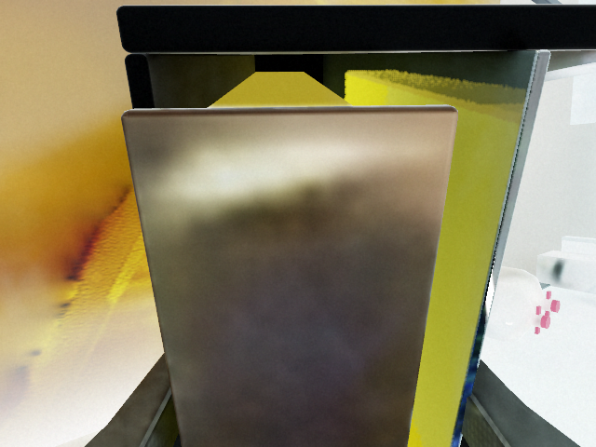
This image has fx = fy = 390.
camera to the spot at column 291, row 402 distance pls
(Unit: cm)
6.1 cm
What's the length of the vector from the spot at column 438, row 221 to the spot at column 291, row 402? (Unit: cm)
3.6 cm
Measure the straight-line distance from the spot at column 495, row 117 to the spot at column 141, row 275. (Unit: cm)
32.6 cm
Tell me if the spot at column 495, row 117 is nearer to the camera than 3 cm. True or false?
False
